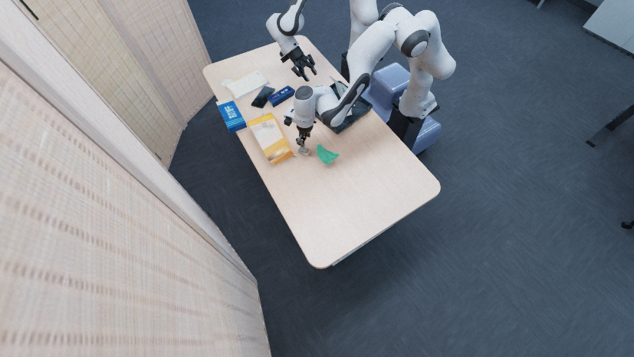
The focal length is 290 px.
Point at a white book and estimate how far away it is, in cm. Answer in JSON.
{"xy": [242, 87], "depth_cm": 164.6}
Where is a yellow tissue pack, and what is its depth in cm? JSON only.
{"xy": [277, 149], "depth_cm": 135.4}
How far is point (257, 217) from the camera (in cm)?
198.6
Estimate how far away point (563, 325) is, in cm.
169.2
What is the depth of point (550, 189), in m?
2.19
